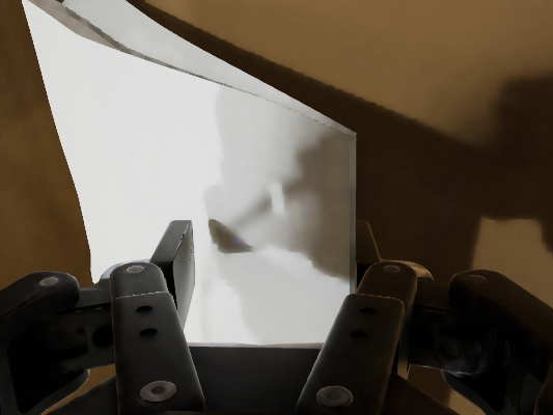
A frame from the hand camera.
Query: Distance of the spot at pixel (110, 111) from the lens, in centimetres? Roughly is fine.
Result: I'd estimate 23 cm.
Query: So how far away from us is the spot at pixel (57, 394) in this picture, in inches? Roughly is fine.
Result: Looks like 5 in.
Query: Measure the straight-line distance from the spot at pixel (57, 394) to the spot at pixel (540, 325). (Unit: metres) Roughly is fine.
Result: About 0.10 m, straight-line.
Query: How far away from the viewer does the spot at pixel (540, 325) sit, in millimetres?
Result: 111 mm.
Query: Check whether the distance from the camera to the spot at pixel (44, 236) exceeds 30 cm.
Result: yep
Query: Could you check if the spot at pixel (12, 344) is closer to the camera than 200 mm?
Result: yep
